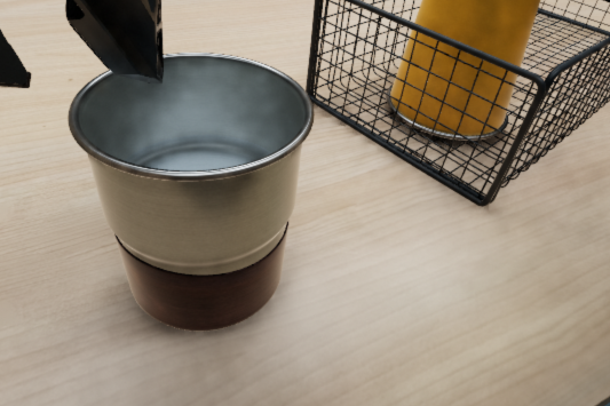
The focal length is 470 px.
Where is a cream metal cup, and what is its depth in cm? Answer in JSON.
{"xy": [200, 200], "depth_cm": 13.4}
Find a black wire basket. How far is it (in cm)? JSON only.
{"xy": [540, 92], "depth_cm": 20.9}
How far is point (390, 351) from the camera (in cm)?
18.4
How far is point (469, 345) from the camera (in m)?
0.19
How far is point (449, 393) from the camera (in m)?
0.17
